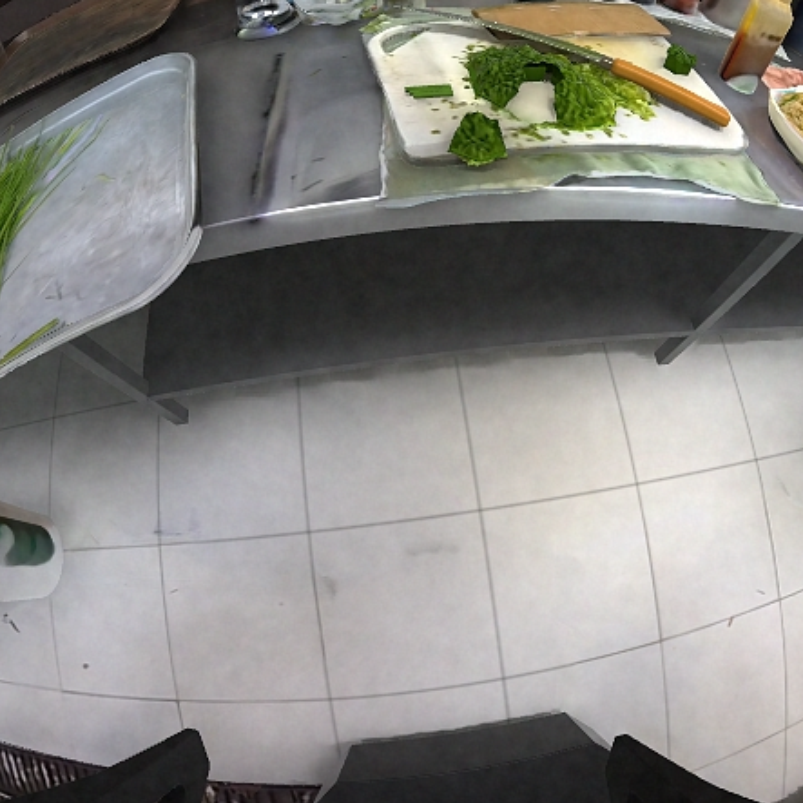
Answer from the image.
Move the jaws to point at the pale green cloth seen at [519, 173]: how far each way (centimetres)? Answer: Right: 7.9 centimetres; up: 23.5 centimetres
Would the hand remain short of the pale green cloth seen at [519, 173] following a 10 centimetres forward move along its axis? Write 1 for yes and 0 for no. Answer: 1
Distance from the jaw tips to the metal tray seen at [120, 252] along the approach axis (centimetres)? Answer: 26.3 centimetres
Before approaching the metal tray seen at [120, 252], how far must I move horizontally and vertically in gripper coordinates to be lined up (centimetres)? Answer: Left: 24.2 centimetres; up: 18.3 centimetres
